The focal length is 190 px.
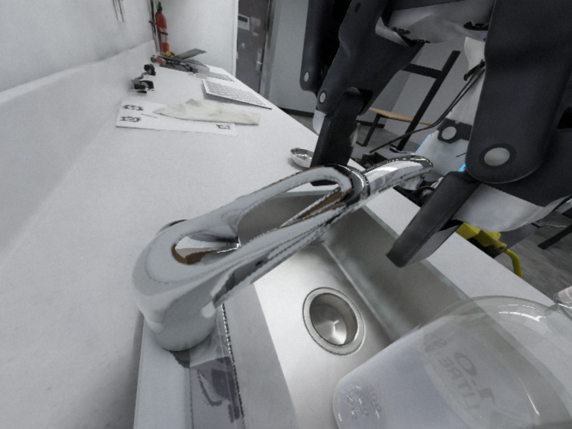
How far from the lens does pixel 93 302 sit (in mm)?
158

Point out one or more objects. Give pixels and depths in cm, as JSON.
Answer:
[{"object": "faucet lever handle", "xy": [166, 267], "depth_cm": 8.5}, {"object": "beige cloth", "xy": [187, 109], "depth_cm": 57.3}, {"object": "calibration board", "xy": [246, 97], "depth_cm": 97.1}, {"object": "white paper sheet", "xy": [143, 115], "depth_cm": 49.8}]

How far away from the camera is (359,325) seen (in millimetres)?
348

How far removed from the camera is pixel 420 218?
0.199 ft

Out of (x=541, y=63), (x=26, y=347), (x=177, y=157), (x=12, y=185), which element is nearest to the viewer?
(x=541, y=63)

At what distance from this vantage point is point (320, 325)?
0.38 m

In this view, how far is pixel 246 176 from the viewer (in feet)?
1.22

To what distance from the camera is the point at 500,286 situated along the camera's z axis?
283 millimetres

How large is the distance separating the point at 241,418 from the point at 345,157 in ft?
0.55

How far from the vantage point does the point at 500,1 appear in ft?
0.12

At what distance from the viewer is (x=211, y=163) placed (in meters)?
0.38

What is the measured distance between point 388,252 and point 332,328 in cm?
37.5

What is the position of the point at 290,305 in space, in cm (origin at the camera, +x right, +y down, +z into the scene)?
(0.9, 16.7, 34.7)

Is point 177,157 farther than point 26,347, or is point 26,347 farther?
point 177,157

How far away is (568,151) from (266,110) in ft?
3.26

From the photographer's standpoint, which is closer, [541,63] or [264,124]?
[541,63]

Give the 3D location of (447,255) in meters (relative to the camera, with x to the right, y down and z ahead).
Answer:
(0.268, 0.068, 0.314)

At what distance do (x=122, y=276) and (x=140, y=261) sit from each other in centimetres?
12.7
